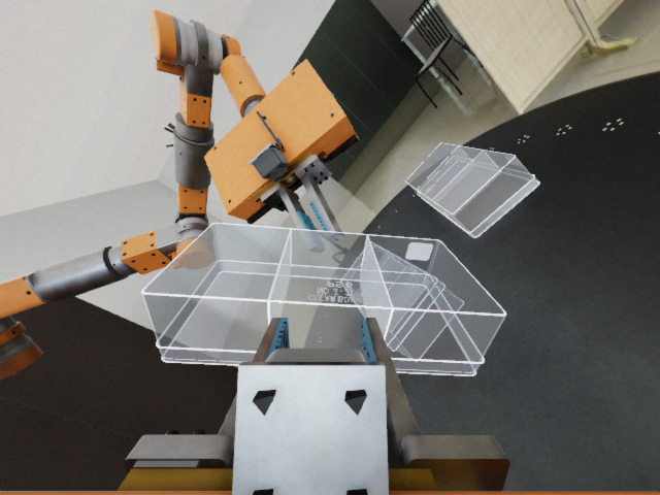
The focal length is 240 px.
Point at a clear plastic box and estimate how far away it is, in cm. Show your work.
Location: (227, 282)
Opposite edges: (148, 282), (494, 299)
Size in pixels = √((494 − 148)² + (299 − 282)²) = 346 px
Physical size ≈ 20.6 cm
Distance = focal length × physical size ÷ size in pixels = 240 × 20.6 ÷ 346 = 14.3 cm
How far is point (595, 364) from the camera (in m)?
0.178
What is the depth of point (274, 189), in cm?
24.2
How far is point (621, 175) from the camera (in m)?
0.235
